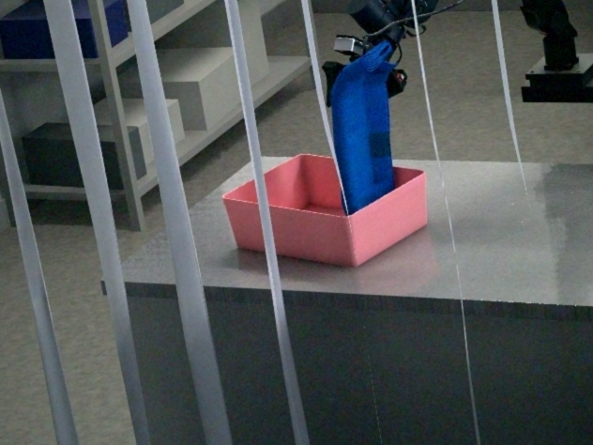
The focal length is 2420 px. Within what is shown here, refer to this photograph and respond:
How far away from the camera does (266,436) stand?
4428 millimetres

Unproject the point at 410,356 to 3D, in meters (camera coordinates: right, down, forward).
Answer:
(0.198, 0.233, 4.218)

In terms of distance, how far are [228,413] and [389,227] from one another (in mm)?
458

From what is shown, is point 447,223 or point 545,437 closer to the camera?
point 545,437

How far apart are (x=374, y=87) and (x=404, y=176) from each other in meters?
0.183

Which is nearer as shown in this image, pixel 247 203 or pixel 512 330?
pixel 512 330

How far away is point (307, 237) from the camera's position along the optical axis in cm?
435.3

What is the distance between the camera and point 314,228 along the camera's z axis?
4329 mm

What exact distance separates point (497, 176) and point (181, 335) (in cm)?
69.2

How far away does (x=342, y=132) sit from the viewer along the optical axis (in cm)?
434.6

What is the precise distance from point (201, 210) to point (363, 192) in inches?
16.32

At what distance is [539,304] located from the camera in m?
4.038

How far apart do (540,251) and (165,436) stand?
0.811m

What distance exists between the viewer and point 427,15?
174.99 inches

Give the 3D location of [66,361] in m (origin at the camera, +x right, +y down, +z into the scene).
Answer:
(-0.586, 0.354, 6.160)

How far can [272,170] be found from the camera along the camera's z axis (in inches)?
179.52

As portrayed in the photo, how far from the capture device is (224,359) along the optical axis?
4.402 meters

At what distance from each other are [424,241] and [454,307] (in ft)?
0.927

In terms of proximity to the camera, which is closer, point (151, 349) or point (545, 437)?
point (545, 437)

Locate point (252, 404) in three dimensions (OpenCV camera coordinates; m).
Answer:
(-0.079, 0.331, 4.414)

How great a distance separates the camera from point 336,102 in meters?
4.323
